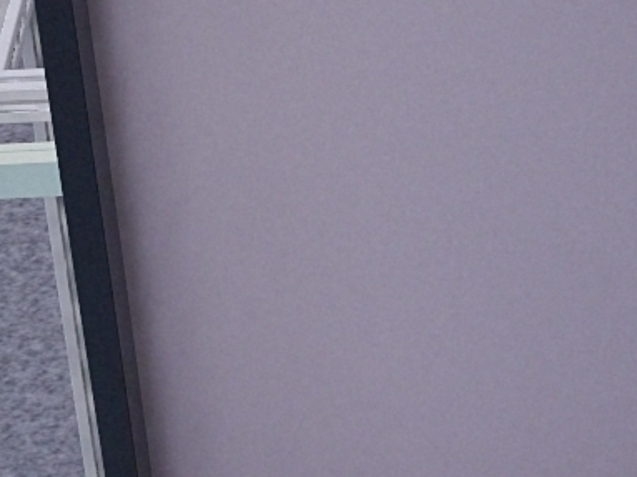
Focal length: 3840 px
Seen from the camera, the point at (x=281, y=414) lies at a depth of 1.45 meters.
From the lens, the point at (x=361, y=476) is about 1.47 meters away.
The point at (x=481, y=457) has a depth from the camera of 1.46 meters.
The segment joining the point at (x=481, y=457) and the point at (x=361, y=476) has a length of 0.05 meters.
Looking through the camera, the point at (x=167, y=7) is about 1.36 meters away.
Along the optical axis, the point at (x=30, y=246) is offset behind the point at (x=609, y=474) by 1.46 meters.
